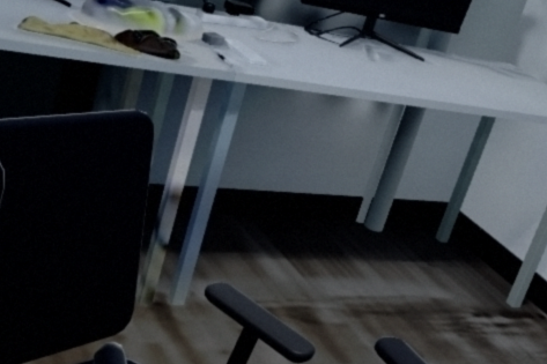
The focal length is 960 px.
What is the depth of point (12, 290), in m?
1.596
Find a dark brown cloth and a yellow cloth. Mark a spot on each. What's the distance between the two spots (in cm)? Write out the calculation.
Dark brown cloth: at (163, 47), depth ≈ 242.1 cm
Yellow cloth: at (66, 32), depth ≈ 232.7 cm
Gap across the image ≈ 22.5 cm
Depth gap = 242.1 − 232.7 = 9.4 cm
Total distance = √(gap across the image² + depth gap²) = √(22.5² + 9.4²) = 24.4 cm
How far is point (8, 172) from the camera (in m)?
1.522
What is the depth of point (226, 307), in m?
1.733
